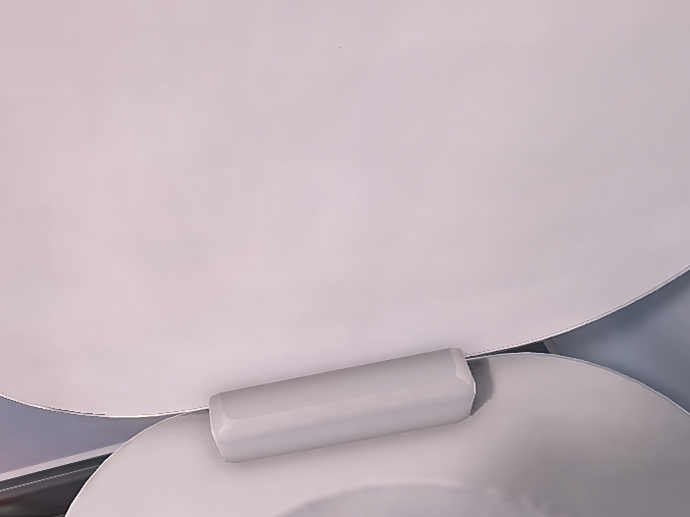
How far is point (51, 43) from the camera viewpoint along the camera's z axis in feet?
0.385

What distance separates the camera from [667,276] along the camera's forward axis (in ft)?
0.823

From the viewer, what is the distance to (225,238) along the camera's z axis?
0.174 meters

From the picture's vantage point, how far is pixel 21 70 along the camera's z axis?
0.393 feet

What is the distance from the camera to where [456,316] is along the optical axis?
0.786ft

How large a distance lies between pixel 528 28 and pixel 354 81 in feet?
0.119

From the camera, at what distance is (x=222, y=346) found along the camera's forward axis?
0.715ft

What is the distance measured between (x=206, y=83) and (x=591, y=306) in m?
0.179

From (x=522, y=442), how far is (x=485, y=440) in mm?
13

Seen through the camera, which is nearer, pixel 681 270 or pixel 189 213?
pixel 189 213

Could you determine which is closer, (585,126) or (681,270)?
(585,126)

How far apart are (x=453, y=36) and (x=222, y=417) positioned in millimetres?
159

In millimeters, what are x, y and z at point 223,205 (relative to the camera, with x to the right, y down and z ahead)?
(-32, -13, 163)

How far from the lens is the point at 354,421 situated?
0.805 feet

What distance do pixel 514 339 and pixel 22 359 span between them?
0.606 feet

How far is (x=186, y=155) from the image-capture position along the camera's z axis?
14.7 cm

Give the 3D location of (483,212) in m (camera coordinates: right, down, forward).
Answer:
(0.037, -0.012, 0.194)

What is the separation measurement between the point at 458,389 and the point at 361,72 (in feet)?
0.467

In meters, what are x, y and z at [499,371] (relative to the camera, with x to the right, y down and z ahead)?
(0.063, 0.048, 0.280)

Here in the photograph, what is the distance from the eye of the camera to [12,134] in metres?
0.130
